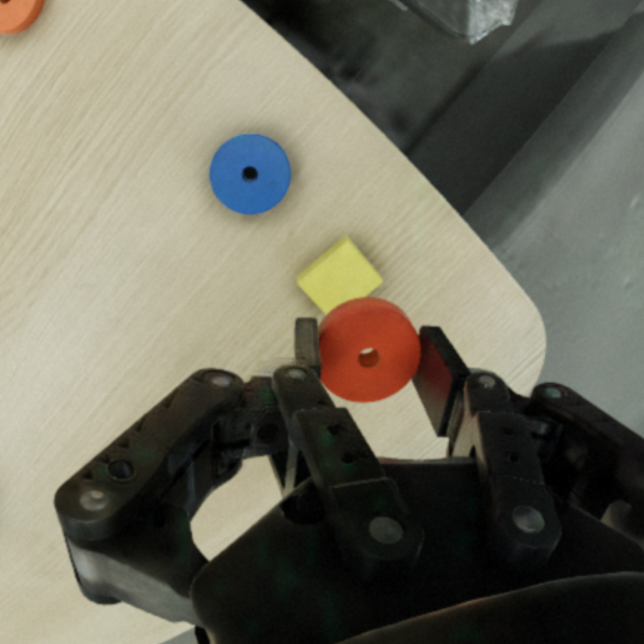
the red-orange ring seen at column 386, row 330 distance from viewpoint (centimetres): 16
far object the surface at column 516, row 559 vs the blue disc seen at column 240, row 151: blue disc seen at column 240, row 151
the surface at column 207, row 15 z distance from camera (centimetres): 19
